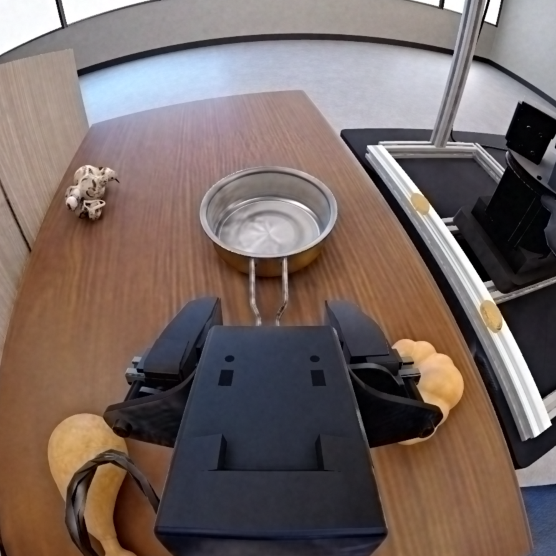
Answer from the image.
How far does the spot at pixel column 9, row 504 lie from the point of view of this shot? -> About 4.4 inches
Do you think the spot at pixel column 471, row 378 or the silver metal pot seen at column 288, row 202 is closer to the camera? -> The spot at pixel column 471, row 378
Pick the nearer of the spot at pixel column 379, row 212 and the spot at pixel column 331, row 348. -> The spot at pixel column 331, row 348
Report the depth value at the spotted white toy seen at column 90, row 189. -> About 9.6 inches
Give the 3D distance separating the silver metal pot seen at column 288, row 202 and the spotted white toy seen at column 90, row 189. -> About 7.2 inches
